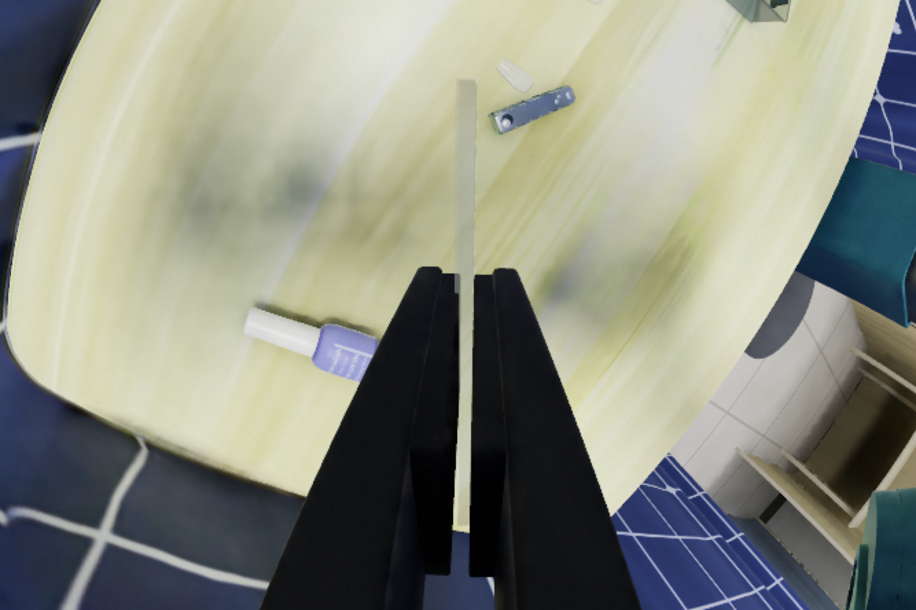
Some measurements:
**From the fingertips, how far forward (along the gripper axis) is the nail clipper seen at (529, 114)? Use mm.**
About 186 millimetres

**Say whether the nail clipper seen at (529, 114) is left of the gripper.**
No

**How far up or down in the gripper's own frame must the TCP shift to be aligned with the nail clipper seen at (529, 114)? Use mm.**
34 millimetres up

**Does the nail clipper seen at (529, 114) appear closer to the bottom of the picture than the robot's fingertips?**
No

